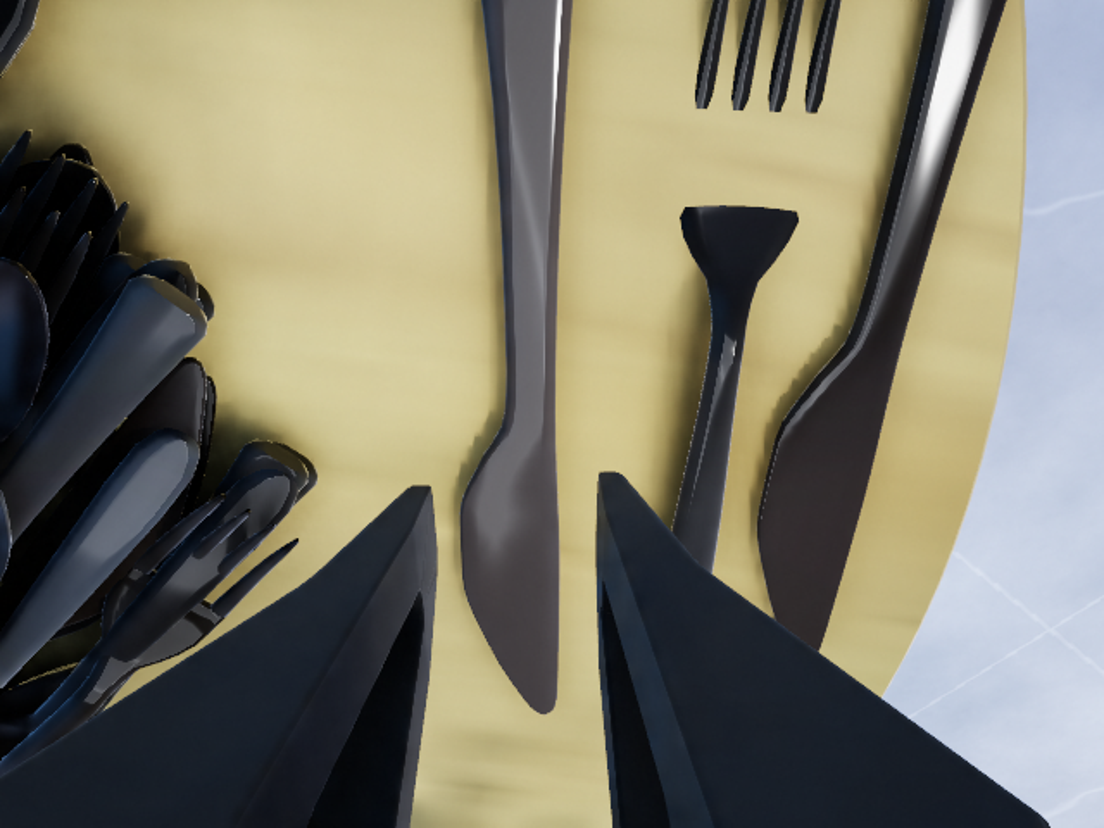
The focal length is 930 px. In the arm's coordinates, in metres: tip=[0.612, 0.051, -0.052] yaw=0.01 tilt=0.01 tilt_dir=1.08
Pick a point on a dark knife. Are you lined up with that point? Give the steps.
Dark knife: at (506, 506)
Where the gripper would land: (522, 345)
Error right in the image: about -0.003 m
Error up in the image: about -0.038 m
Image right, in the arm's axes = (cos(yaw), sin(yaw)) = (cos(0.01), sin(0.01)) = (1.000, 0.010)
Image up, in the arm's axes = (-sin(yaw), cos(yaw)) = (-0.010, 1.000)
Move = error right * image right + error up * image up = -0.003 * (1.000, 0.010) + (-0.038) * (-0.010, 1.000) = (-0.003, -0.038) m
Target = tip + move = (0.612, 0.051) + (-0.003, -0.038) = (0.609, 0.013) m
Length of the move = sqrt((-0.003)^2 + (-0.038)^2) = 0.038 m
Lined up (within 0.02 m)? 0.038 >= 0.02, so no
